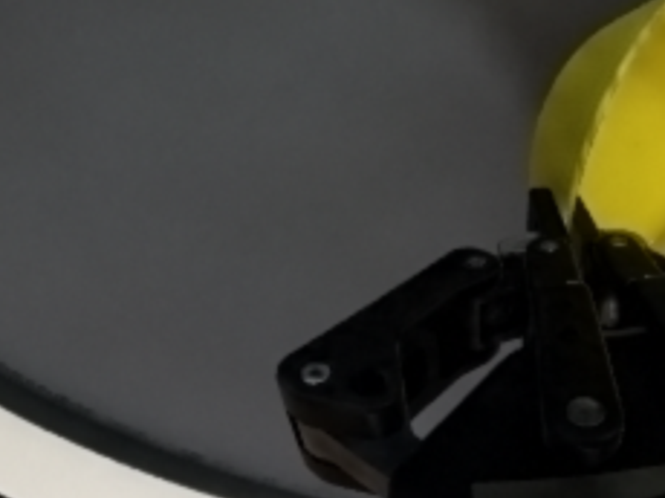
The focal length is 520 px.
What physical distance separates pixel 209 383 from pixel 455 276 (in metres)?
0.232

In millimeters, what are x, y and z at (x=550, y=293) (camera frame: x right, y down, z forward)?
(41, 9, 93)

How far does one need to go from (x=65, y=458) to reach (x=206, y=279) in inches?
7.65

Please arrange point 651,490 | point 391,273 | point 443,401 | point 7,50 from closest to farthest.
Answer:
point 651,490 → point 7,50 → point 391,273 → point 443,401

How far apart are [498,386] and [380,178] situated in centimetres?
18.6

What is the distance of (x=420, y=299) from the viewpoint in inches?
4.19

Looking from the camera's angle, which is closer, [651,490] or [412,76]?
[651,490]

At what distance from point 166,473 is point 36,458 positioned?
0.108m

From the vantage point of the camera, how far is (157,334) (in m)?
0.286

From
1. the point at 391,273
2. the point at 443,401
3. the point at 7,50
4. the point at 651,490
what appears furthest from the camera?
the point at 443,401

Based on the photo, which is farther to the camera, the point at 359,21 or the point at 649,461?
the point at 359,21

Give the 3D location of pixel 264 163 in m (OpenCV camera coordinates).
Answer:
(-0.033, -0.040, 0.249)

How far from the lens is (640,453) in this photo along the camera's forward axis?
6.5 centimetres

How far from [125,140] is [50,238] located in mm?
70

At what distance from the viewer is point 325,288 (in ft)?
0.940

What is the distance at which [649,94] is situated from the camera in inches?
7.55

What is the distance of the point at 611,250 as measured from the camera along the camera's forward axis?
109 millimetres

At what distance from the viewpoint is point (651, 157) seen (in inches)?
8.20

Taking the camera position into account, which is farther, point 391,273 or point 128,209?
point 391,273

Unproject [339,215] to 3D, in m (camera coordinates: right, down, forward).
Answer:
(0.004, -0.017, 0.267)

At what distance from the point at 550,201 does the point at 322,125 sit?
0.130 meters

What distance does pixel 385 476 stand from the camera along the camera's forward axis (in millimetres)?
80

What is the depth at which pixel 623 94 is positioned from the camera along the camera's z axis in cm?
18.9
